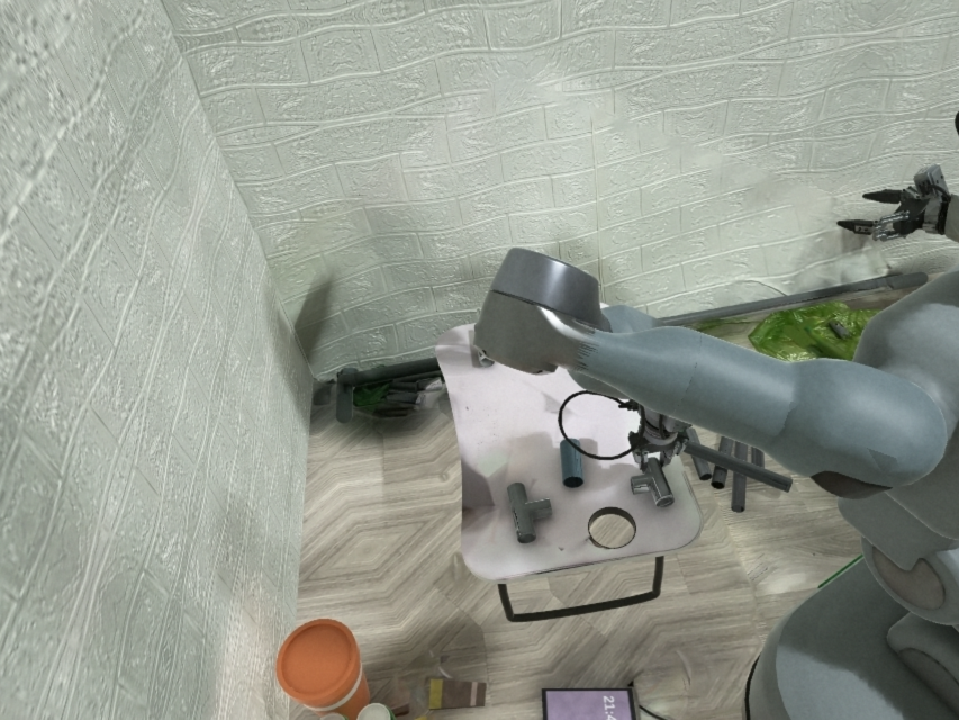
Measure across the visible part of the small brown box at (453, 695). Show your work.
Physical size ~ 10.0 cm
Opposite edges: (429, 695), (485, 695)
Size in the image = 485 - 429 = 56 px
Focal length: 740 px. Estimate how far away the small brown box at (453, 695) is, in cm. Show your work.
Depth = focal length * physical size / size in the image = 740 * 10.0 / 56 = 132.1 cm
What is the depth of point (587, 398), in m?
1.417
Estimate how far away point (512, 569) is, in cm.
118.5
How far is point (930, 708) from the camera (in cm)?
96.8
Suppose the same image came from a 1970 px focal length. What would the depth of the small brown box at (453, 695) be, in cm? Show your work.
Depth = focal length * physical size / size in the image = 1970 * 10.0 / 56 = 351.8 cm
